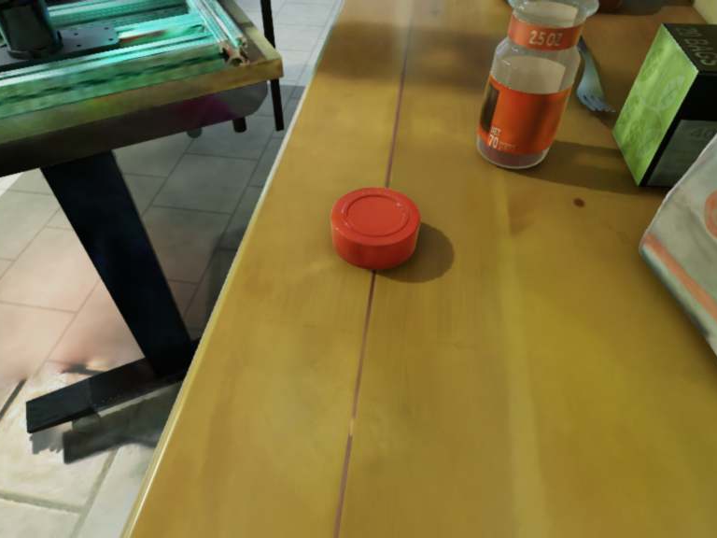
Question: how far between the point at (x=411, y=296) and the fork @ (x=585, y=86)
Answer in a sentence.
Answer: Between the point at (x=411, y=296) and the fork @ (x=585, y=86), the distance is 283 millimeters.

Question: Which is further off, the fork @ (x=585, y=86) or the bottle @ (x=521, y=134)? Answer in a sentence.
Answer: Between the fork @ (x=585, y=86) and the bottle @ (x=521, y=134), the more distant from the lens is the fork.

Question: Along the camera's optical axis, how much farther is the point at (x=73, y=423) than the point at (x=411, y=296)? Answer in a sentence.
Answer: The difference in camera distance, the point at (x=73, y=423) minus the point at (x=411, y=296), is 796 millimeters.

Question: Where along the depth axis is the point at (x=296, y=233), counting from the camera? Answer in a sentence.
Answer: The distance from the camera to the point at (x=296, y=233) comes out to 312 millimeters.

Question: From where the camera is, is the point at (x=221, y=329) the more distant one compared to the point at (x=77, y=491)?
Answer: no

